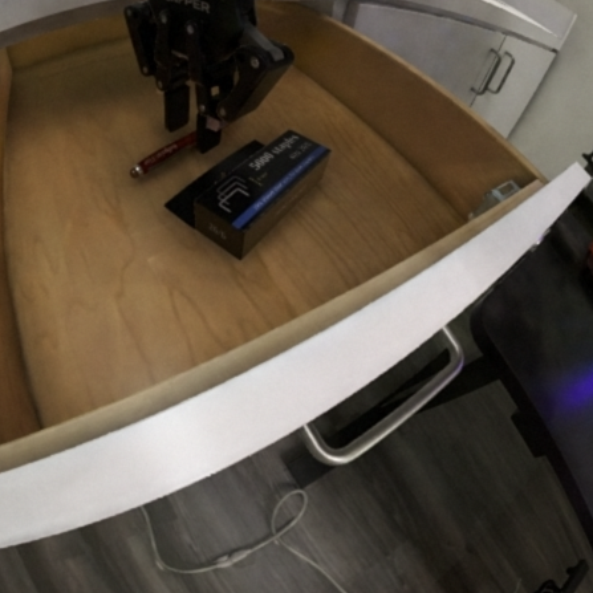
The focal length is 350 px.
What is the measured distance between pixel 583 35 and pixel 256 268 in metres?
1.18

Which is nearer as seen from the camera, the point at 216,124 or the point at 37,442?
the point at 37,442

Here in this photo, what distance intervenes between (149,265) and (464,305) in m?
0.18

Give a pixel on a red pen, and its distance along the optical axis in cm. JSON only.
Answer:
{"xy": [147, 165], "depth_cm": 23.2}

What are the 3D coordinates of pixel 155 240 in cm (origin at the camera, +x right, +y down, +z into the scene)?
(-9.3, -3.6, 21.5)

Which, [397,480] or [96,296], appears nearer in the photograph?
[96,296]

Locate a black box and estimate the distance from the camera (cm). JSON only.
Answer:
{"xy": [259, 179], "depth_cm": 21.6}

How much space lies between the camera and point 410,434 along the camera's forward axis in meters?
0.91

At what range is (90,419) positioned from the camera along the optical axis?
0.09m

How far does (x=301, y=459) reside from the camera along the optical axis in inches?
30.02

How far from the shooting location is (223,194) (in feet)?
0.67

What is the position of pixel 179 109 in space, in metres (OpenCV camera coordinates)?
(-0.089, -0.144, 0.230)

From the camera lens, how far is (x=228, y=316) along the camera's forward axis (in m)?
0.20

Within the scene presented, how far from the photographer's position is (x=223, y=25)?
0.14 metres

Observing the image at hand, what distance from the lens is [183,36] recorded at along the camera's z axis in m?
0.16

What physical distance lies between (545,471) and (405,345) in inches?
52.67

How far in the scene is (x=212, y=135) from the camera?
0.756 ft

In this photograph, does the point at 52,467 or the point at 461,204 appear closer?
the point at 52,467

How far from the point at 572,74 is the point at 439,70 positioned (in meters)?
0.68
